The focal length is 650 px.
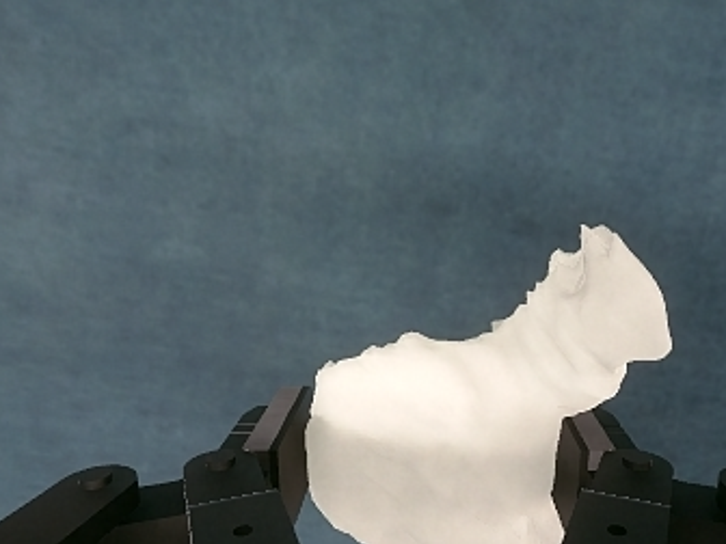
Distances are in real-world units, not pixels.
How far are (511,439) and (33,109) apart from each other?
0.619 feet

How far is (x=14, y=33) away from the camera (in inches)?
8.80

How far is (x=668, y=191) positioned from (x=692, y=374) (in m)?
0.066

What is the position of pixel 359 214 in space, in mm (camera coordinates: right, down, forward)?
(0, -19, 222)

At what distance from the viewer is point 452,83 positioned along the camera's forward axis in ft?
0.690

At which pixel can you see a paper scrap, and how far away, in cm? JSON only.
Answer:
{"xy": [441, 415], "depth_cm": 12.5}

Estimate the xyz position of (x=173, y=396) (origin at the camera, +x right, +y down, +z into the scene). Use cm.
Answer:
(-6.8, 4.6, 24.2)

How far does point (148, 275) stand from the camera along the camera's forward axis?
9.23 inches

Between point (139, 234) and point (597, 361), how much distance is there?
169 millimetres

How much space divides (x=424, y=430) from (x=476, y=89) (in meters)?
0.123

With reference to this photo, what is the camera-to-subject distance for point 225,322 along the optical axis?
23.5cm

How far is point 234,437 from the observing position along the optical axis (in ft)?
0.439

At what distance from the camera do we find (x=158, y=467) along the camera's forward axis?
0.816 ft

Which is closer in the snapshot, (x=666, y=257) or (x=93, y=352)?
(x=666, y=257)

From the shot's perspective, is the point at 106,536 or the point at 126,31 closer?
the point at 106,536

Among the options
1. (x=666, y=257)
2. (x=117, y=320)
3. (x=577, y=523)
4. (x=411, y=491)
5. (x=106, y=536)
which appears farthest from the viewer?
(x=117, y=320)

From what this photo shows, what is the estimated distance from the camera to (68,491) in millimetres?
105

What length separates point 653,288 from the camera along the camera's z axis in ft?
0.351
